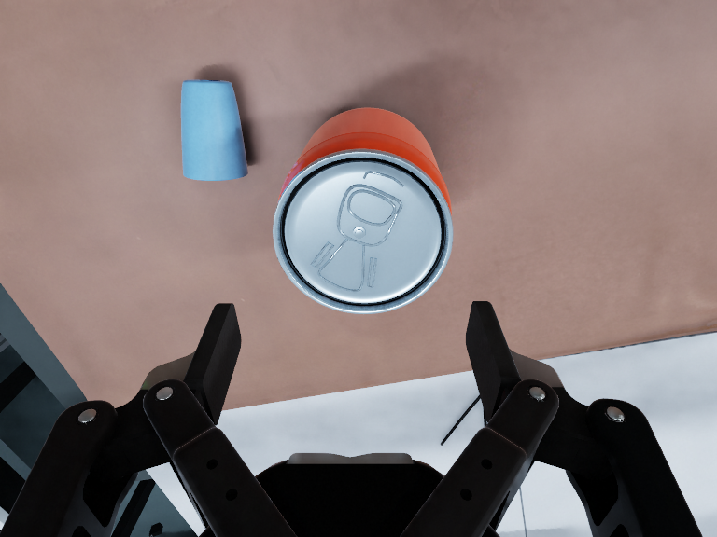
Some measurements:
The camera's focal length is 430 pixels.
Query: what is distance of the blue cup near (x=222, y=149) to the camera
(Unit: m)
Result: 0.508 m
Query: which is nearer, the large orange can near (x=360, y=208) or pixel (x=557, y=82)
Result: The large orange can near (x=360, y=208)
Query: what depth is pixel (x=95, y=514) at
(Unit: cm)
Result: 11.4 cm
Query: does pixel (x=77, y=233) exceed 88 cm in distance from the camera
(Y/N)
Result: N
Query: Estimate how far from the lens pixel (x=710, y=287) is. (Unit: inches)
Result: 25.4 in
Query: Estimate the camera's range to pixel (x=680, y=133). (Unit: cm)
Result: 53.8 cm
